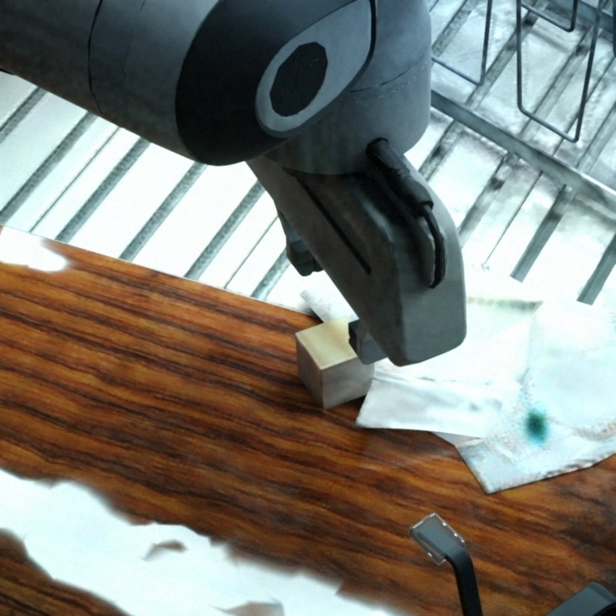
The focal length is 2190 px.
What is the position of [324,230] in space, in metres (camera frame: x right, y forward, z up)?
(0.008, 1.011, 0.036)

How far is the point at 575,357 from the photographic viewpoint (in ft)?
3.61

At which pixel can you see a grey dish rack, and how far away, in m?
[468,121], 1.253 m

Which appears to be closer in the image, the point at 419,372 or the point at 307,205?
the point at 307,205

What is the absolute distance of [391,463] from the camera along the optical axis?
3.528ft

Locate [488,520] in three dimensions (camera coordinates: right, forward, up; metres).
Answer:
(0.086, 1.046, -0.101)

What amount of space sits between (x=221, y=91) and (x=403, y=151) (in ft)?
0.52

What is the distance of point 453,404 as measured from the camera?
1092 millimetres

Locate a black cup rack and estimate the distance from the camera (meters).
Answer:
(450, 548), 0.845 meters

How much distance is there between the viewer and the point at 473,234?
119.7 cm

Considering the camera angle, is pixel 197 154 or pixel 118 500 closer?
pixel 197 154

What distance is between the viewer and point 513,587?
40.01 inches

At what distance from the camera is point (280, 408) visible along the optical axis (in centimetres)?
110.6

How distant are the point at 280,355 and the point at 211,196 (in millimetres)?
135

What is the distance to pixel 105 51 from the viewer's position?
0.85 metres

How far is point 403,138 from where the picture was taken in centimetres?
97.1

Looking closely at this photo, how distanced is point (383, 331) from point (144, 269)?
240 mm

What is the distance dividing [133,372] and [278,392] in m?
0.08
